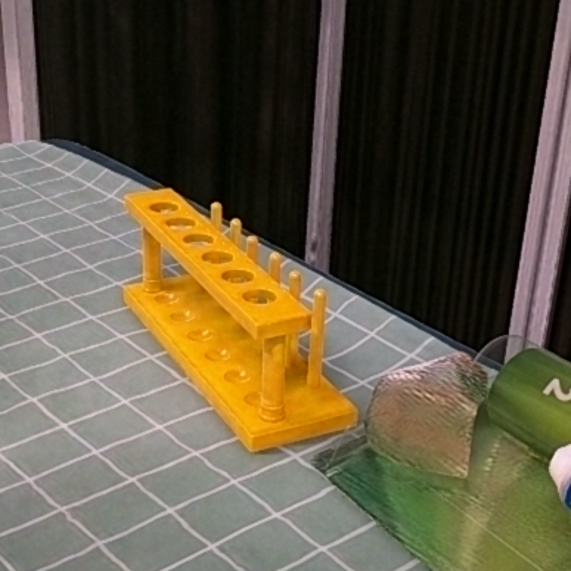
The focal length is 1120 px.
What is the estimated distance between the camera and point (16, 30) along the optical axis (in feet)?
4.160

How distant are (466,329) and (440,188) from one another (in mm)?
164

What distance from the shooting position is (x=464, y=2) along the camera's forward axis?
1.195 meters

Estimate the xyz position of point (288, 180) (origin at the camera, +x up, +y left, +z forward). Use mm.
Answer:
(143, -4, 1544)

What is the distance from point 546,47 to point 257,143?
51.0 cm

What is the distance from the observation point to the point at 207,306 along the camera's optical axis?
83.3 cm

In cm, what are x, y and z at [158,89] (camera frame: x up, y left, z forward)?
(24.1, 15.6, 139.6)

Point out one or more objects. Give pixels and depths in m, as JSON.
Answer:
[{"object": "yellow test tube rack", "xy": [250, 345], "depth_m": 0.780}]

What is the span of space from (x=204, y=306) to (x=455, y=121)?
0.514 metres

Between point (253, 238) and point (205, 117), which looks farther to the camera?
point (205, 117)

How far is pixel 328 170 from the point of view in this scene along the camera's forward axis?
1543 mm

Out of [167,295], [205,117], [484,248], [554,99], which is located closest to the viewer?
[167,295]

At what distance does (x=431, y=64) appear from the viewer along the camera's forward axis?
1272mm

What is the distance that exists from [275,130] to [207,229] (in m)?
0.749

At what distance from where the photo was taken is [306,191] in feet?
5.130

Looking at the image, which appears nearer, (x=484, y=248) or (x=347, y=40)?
(x=484, y=248)

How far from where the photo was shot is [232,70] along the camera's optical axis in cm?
143.9

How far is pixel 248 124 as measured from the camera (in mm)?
1481
